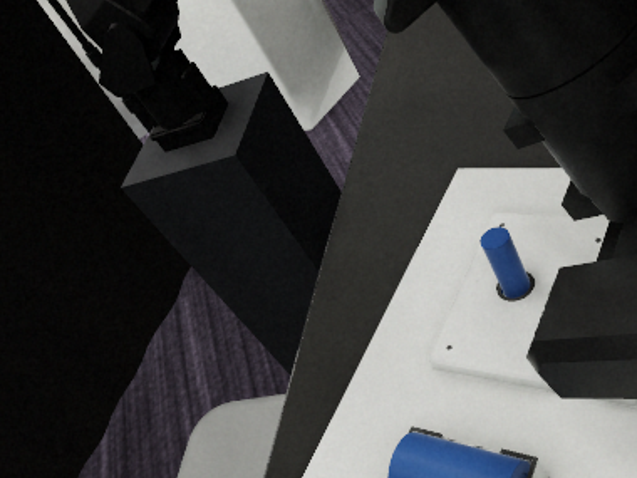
(1) Check whether the distance from the camera to the large blue cylinder near (486, 475) exceeds 50 cm. Format: JSON
Solution: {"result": false}
(2) how far away is point (582, 71) from point (473, 441)
Give it in cm. Format: JSON
Solution: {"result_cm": 19.7}
(3) Camera-to-point (317, 289) range (cm)? Format: JSON
Solution: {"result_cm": 47.7}
(4) what's the real distance the large blue cylinder near (486, 475) to point (319, 41)
Give it in cm. Format: JSON
Solution: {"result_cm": 192.6}
(5) Range to point (383, 435) (cm)? Format: JSON
Solution: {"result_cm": 36.4}
(6) For this image, determine the depth of point (473, 441). Give it in cm. Format: JSON
Solution: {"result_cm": 33.5}
(7) closer to camera: point (582, 71) or point (319, 41)? Format: JSON
Solution: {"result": "point (582, 71)"}
(8) What distance separates point (383, 435) from point (572, 297) (cm)? Format: JSON
Solution: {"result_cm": 16.6}
